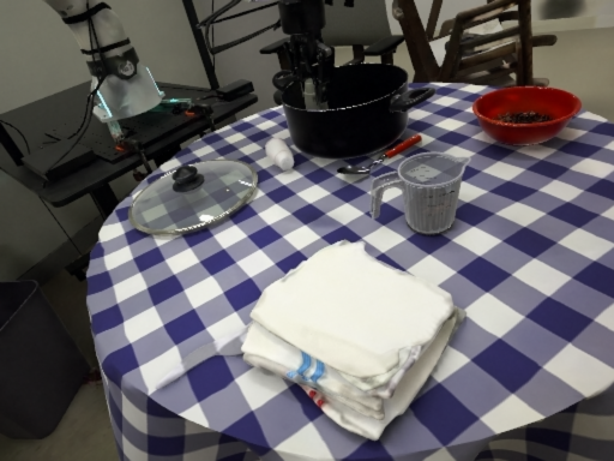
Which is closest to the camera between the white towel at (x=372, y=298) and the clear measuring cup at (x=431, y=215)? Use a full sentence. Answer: Comparing the white towel at (x=372, y=298) with the clear measuring cup at (x=431, y=215), the nearer to the camera is the white towel.
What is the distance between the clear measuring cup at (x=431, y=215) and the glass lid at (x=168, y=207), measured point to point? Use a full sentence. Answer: Measured in 3D, the distance from the clear measuring cup at (x=431, y=215) to the glass lid at (x=168, y=207) is 17.1in.
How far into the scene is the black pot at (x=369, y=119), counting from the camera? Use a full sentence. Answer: Seen from the camera, the black pot at (x=369, y=119) lies at a depth of 27.0in.
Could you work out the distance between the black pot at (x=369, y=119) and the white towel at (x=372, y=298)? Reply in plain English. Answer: Straight-line distance, the black pot at (x=369, y=119) to the white towel at (x=372, y=298): 14.9in.
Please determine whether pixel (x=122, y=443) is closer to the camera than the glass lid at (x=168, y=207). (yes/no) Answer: Yes.
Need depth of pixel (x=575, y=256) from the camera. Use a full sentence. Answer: The distance from the camera to pixel (x=575, y=256) is 18.4in.
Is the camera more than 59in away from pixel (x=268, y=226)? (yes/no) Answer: No.
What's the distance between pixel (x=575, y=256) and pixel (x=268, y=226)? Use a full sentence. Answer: As the crow flies, pixel (x=575, y=256) to pixel (x=268, y=226) is 16.2in.
